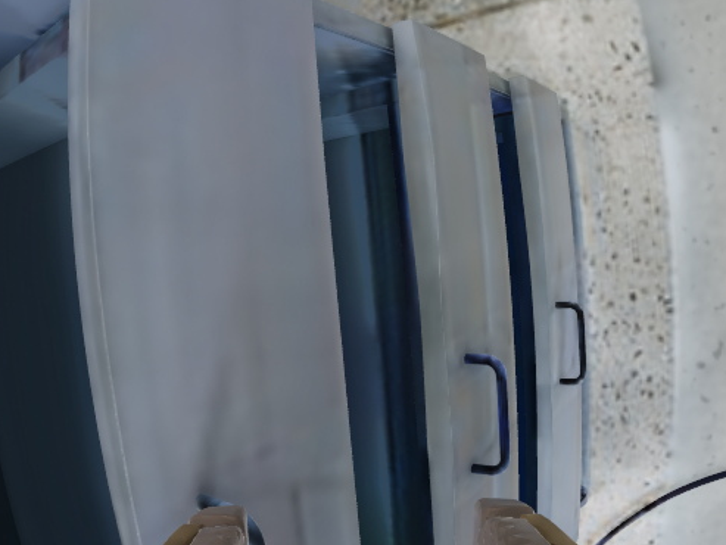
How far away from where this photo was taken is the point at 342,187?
564mm

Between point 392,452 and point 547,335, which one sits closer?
point 392,452

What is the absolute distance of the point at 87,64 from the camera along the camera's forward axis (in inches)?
7.31

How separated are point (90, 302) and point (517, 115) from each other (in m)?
0.517

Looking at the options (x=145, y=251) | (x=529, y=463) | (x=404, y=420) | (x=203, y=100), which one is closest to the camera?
(x=145, y=251)

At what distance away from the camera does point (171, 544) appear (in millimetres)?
106

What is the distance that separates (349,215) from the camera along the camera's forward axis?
563mm

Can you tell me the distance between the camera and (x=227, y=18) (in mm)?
243

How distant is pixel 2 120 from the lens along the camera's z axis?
315mm

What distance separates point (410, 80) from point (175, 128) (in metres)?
0.219

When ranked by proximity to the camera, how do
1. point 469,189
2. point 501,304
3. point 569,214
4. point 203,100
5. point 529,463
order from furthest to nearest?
1. point 569,214
2. point 529,463
3. point 501,304
4. point 469,189
5. point 203,100

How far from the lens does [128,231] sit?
0.664ft

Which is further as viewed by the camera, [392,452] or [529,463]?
[529,463]

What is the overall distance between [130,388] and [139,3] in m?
0.152

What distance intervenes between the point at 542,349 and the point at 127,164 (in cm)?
51.7

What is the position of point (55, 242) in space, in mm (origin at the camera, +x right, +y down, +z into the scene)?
(-251, -19, 425)

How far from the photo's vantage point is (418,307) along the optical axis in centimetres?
42.4

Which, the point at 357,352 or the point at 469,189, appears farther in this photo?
the point at 357,352

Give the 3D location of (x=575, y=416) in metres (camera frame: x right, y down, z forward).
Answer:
(0.272, 0.190, 0.698)

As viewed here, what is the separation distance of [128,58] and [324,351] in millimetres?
171

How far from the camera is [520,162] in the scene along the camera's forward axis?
603 mm

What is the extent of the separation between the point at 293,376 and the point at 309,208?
0.084 m

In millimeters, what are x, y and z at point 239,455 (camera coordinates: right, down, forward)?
(-54, 83, 245)
